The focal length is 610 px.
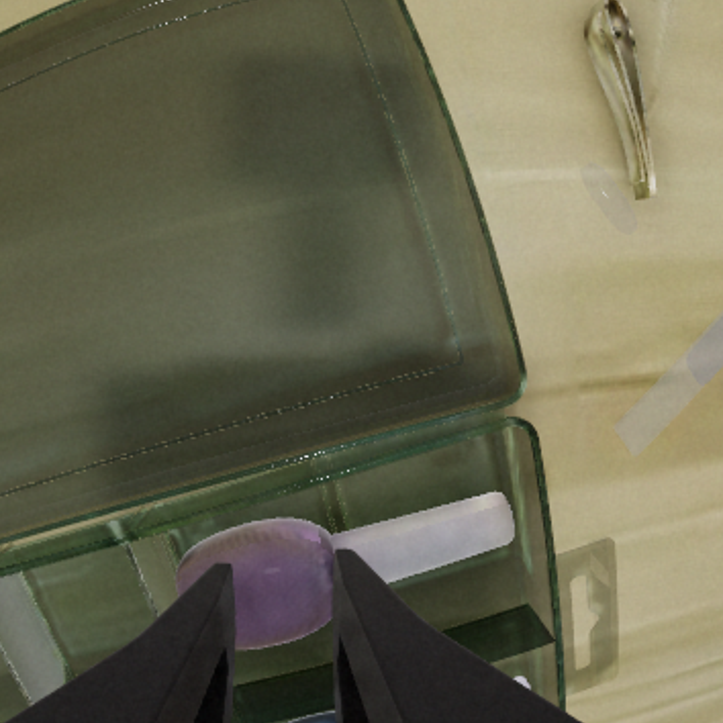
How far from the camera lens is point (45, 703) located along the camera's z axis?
0.043 meters

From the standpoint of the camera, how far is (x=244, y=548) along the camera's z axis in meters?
0.141

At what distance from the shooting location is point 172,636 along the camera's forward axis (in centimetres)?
6.2

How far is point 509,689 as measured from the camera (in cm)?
4.7

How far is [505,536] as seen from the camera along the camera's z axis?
0.492ft

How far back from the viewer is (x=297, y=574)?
14.1 centimetres

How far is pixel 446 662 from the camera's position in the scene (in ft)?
0.171

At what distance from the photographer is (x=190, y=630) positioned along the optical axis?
64 mm

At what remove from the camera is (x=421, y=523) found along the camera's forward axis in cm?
15.0
